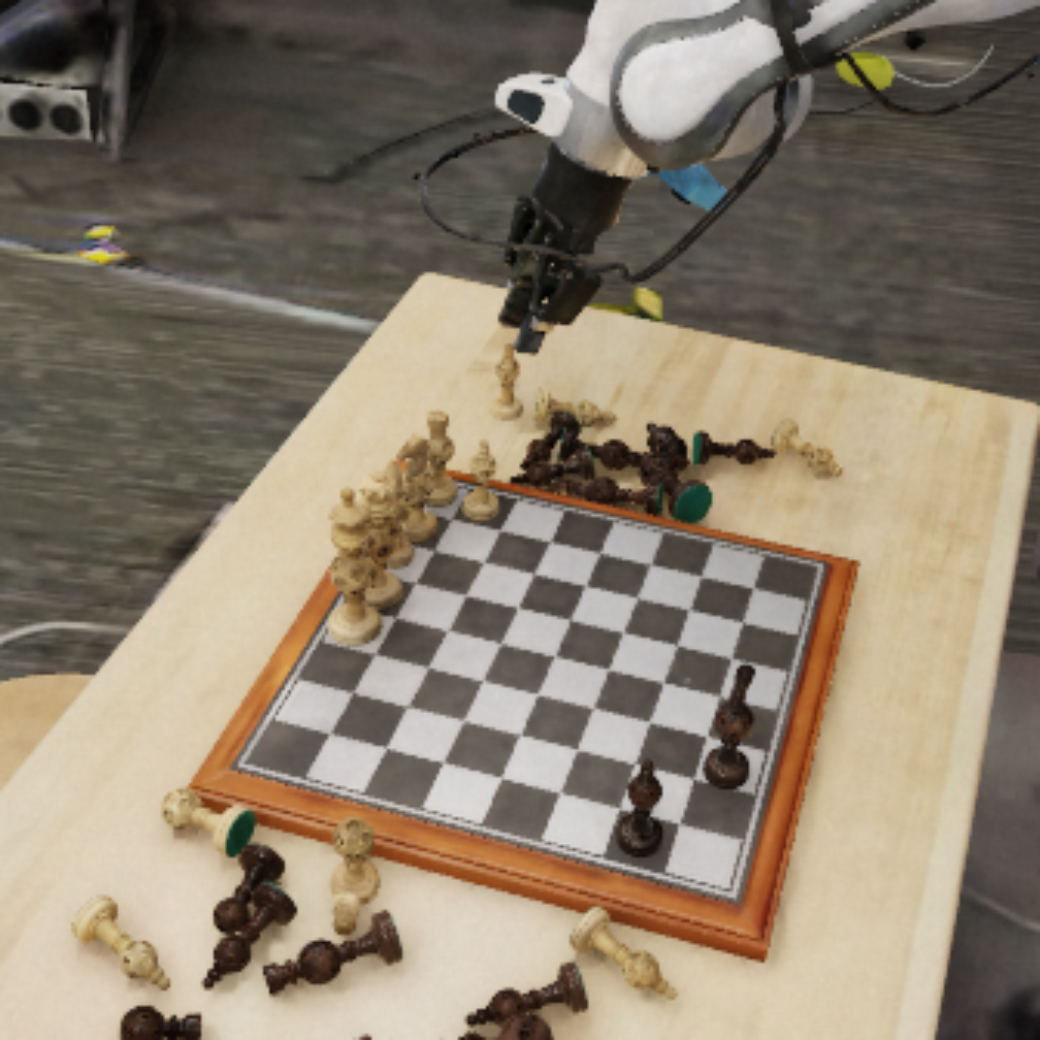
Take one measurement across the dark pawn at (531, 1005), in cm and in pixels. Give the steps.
Physical size ≈ 5.8 cm
Edge pixels: (490, 1024), (584, 982)
Size in the image = √((584 - 490)² + (1024 - 982)²) = 103 px
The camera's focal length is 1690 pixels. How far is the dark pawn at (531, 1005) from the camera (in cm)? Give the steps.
Distance from the camera = focal length · physical size / size in the image = 1690 · 5.8 / 103 = 95.2 cm
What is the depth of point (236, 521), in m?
1.314
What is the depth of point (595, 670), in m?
1.173
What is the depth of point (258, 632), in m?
1.213
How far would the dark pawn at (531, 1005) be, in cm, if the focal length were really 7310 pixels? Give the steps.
Distance from the camera = focal length · physical size / size in the image = 7310 · 5.8 / 103 = 411.6 cm
